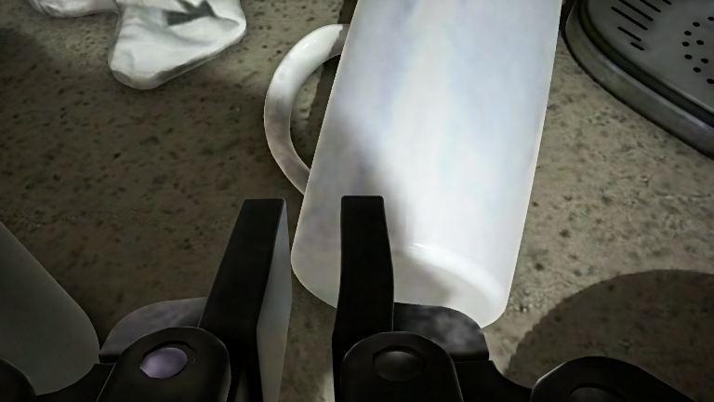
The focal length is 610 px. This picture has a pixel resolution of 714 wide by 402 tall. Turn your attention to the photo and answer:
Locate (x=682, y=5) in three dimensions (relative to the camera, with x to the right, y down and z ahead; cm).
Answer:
(15.9, -9.5, 29.8)

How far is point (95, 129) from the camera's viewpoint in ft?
0.93

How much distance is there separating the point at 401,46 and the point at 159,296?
0.13m

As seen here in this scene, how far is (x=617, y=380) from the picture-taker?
6.0 centimetres

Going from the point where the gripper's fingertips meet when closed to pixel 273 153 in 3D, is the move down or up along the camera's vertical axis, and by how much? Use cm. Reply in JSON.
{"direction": "up", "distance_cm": 2.8}

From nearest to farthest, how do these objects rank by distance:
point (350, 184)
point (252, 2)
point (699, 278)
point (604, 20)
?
point (350, 184)
point (699, 278)
point (604, 20)
point (252, 2)

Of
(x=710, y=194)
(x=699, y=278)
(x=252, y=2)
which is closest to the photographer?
(x=699, y=278)

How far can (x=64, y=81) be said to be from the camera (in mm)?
300

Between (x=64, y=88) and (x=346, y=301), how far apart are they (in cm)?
27.1

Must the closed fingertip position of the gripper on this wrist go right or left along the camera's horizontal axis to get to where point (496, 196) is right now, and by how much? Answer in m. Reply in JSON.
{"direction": "right", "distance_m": 0.050}

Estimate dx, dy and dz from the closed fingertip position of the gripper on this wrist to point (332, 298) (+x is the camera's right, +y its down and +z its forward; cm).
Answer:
(-0.1, 2.6, 10.6)

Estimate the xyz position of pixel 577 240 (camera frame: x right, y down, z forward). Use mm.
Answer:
(90, 16, 250)

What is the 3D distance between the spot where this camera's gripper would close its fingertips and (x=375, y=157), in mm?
79

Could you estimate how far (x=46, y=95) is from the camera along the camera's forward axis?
0.970ft

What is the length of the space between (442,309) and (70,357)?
0.16m

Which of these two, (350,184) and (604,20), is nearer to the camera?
(350,184)

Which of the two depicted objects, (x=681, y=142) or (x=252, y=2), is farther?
(x=252, y=2)

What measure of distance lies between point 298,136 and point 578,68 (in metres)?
0.14

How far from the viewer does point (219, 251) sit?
0.25 meters

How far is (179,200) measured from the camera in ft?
0.86

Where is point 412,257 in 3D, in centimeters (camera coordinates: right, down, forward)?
(1.5, 1.6, 17.1)

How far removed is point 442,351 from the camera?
6.5 cm

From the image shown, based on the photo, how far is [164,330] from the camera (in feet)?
0.22

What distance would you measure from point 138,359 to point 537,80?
18.3cm

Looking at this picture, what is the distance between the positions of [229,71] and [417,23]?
0.423 feet

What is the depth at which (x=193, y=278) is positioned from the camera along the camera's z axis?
24.3 centimetres

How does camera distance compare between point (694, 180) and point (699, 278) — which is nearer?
point (699, 278)
